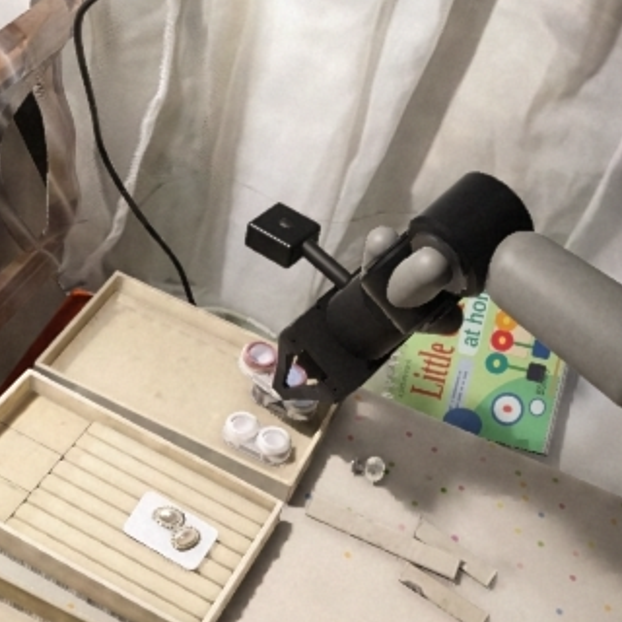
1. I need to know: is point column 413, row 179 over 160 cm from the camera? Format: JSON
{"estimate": false}
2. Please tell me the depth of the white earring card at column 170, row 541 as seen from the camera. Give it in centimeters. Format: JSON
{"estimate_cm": 92.2}
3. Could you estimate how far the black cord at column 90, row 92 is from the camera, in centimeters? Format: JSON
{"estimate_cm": 89.5}
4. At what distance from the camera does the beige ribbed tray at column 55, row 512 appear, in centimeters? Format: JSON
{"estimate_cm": 92.5}
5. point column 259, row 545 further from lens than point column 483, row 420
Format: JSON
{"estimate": false}
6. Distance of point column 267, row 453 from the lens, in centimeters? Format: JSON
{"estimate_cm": 99.8}
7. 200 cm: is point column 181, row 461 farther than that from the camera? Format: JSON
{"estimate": false}
